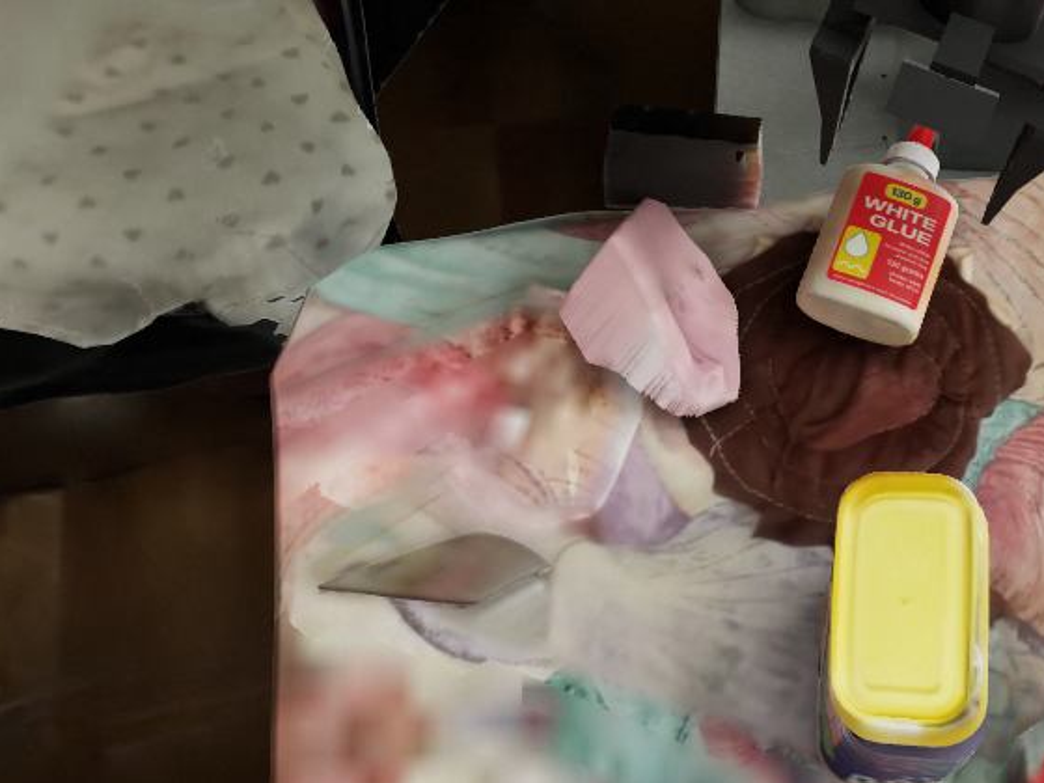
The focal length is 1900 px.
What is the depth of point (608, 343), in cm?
93.1
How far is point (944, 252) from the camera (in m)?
0.959
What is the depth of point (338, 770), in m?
0.860
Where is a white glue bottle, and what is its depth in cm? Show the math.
Location: (890, 219)
Opposite edges: (821, 229), (939, 269)
Apparent size = √((939 − 821)² + (269 − 229)²) = 125 px
Physical size ≈ 6.2 cm
Distance from the camera = focal length × physical size ÷ apparent size = 1900 × 6.2 ÷ 125 = 94.2 cm
